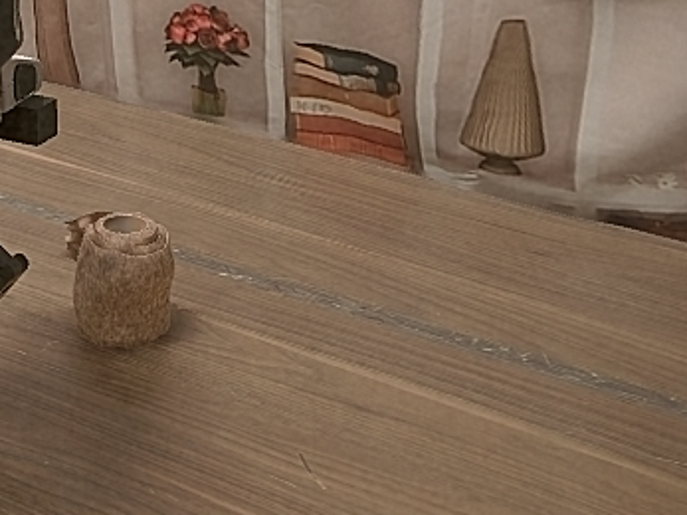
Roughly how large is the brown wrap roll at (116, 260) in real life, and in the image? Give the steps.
True size ~ 9.5 cm
Edges: (116, 212), (116, 346)
Size in the image = 346 - 212 = 134 px
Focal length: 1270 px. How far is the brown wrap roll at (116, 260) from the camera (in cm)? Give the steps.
Depth = focal length * true size / size in the image = 1270 * 9.5 / 134 = 90.0 cm
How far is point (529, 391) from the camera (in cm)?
85.5
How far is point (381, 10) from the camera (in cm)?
116.1
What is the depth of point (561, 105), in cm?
111.0
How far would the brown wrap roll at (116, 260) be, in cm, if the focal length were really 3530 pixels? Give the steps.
Depth = focal length * true size / size in the image = 3530 * 9.5 / 134 = 250.3 cm
